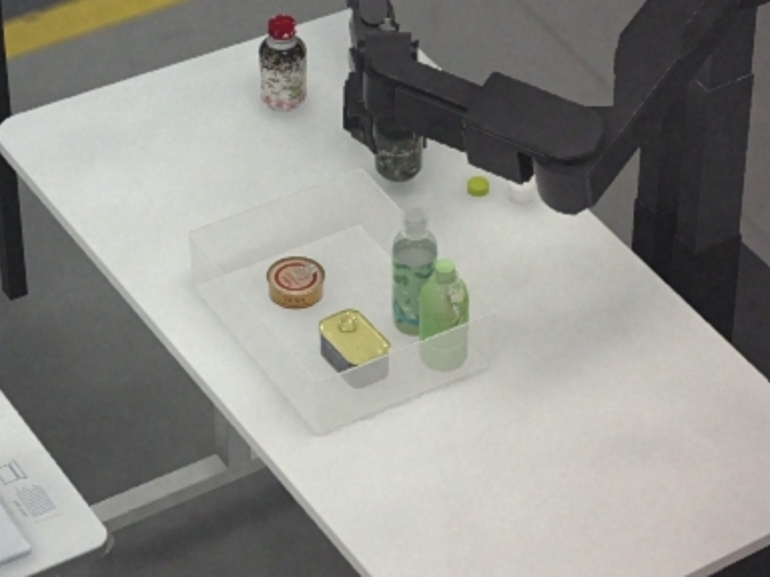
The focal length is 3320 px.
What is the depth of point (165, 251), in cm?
436.1
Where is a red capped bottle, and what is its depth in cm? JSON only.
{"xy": [283, 71], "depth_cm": 452.7}
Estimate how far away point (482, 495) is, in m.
4.000
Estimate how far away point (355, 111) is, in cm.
415.2
